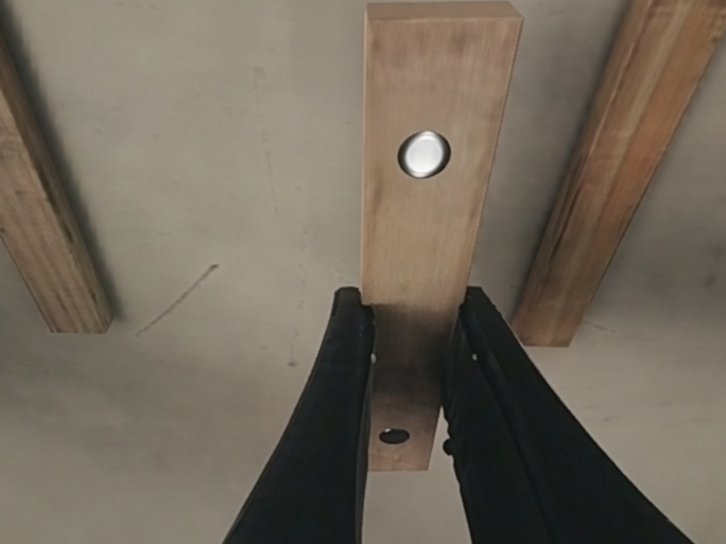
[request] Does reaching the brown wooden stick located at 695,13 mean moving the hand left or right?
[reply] right
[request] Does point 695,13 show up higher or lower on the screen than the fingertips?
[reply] higher
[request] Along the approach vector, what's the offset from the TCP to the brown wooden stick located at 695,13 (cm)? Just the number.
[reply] 3.8
